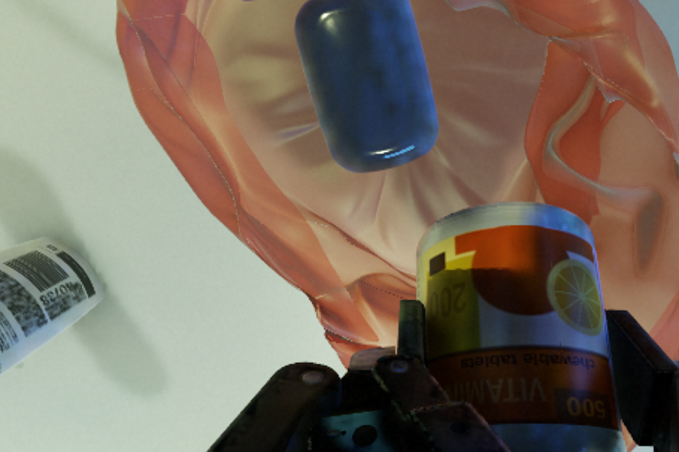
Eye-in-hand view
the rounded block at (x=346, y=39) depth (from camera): 18.3 centimetres.
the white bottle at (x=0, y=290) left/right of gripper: Left.
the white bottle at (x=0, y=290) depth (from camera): 23.3 centimetres.
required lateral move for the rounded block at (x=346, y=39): Left.
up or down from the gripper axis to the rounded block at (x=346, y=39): Up.
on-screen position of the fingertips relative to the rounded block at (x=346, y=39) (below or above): Below.
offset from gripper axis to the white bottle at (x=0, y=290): 20.1 centimetres left, 1.2 centimetres down.
